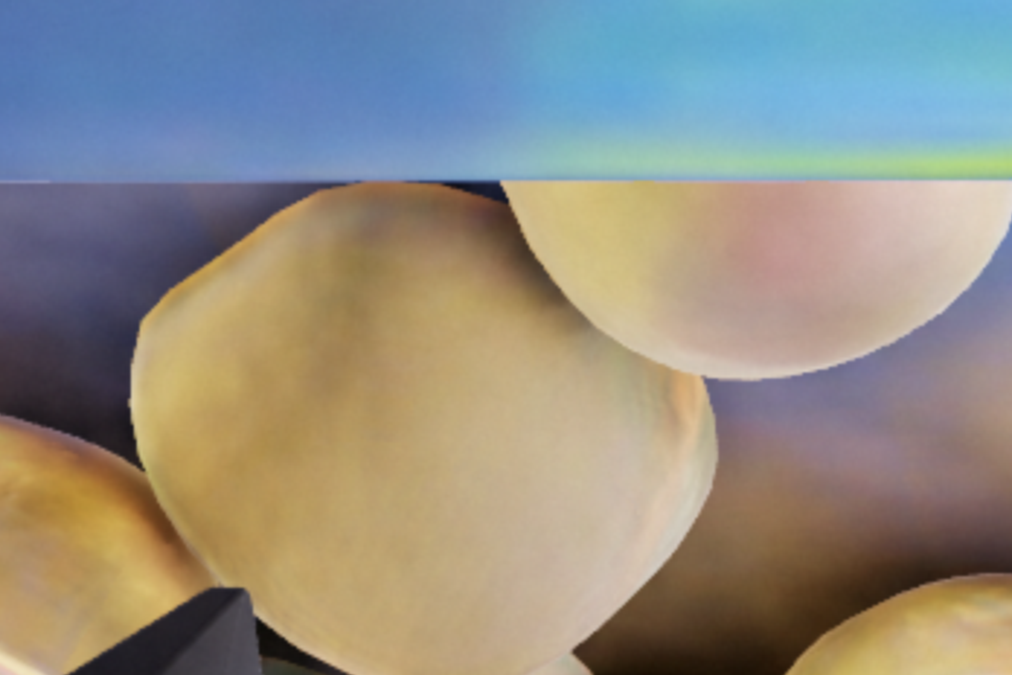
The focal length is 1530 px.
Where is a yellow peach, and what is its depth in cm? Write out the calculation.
Pixel: (504, 516)
Opposite edges: (213, 259), (610, 614)
Size in pixels = sqrt((610 - 213)^2 + (614 - 259)^2) = 533 px
True size ≈ 5.9 cm
Depth = focal length * true size / size in pixels = 1530 * 5.9 / 533 = 16.9 cm
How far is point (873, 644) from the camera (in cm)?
19.1
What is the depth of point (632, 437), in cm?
16.9
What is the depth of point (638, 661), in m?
0.228
